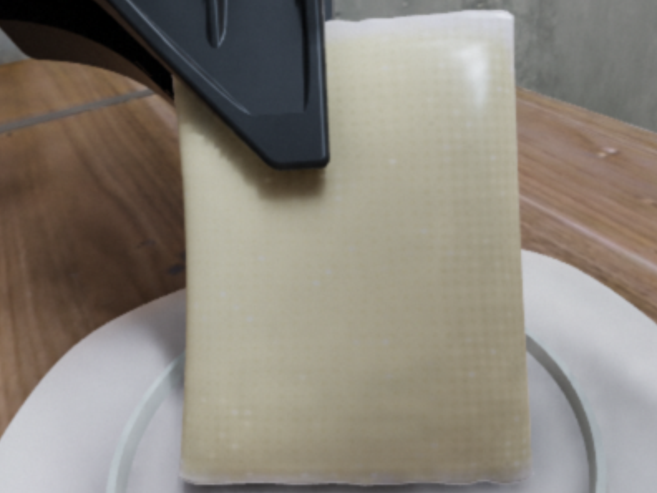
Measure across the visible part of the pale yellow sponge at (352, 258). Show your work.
True size ≈ 10.4 cm
Opposite edges: (350, 21), (355, 484)
Size in the image = √((355 − 350)² + (484 − 21)²) = 463 px
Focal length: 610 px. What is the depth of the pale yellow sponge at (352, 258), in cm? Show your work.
Depth = focal length × true size ÷ size in the image = 610 × 10.4 ÷ 463 = 13.7 cm
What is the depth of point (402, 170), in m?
0.130
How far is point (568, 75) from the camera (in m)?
1.066
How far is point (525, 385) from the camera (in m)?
0.133
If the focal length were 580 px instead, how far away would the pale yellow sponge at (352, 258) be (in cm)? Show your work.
Depth = focal length × true size ÷ size in the image = 580 × 10.4 ÷ 463 = 13.0 cm
